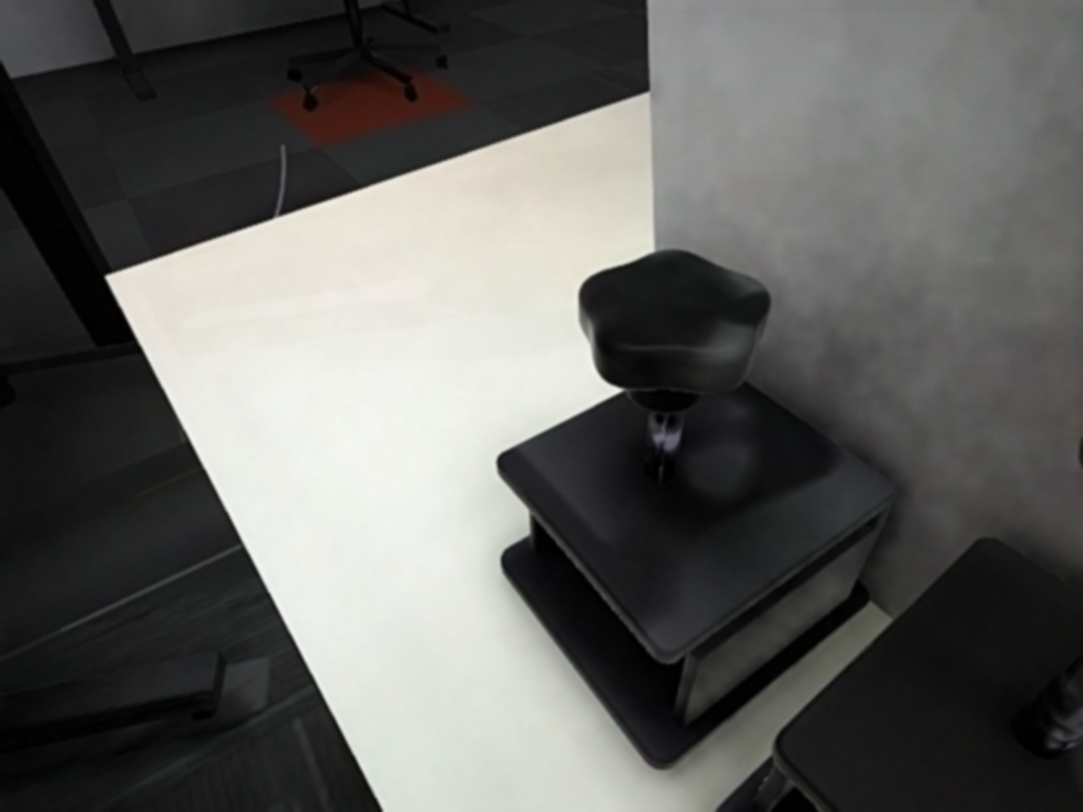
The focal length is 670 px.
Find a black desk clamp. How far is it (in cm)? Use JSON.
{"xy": [657, 592], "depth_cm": 16.8}
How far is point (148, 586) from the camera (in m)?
1.00
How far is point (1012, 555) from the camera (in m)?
0.16
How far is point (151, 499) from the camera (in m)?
1.12
